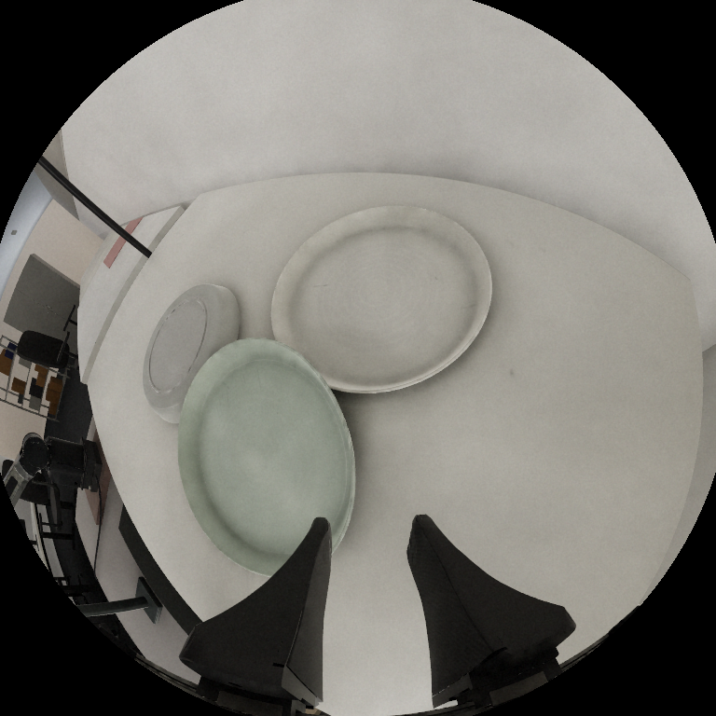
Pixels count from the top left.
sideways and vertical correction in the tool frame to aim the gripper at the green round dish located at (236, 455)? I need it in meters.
0.105 to the left / 0.021 down
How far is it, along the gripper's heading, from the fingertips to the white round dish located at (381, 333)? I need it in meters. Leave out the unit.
0.123
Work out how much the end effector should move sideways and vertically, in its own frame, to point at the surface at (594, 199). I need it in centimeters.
24.3 to the right / 22.8 up
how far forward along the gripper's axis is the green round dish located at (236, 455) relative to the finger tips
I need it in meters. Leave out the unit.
0.101
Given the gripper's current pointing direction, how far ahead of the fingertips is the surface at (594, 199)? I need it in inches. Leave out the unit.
3.8
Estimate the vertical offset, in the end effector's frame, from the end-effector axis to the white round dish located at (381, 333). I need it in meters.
0.076 up
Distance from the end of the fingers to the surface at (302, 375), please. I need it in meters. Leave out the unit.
0.120
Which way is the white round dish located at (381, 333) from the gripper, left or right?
right
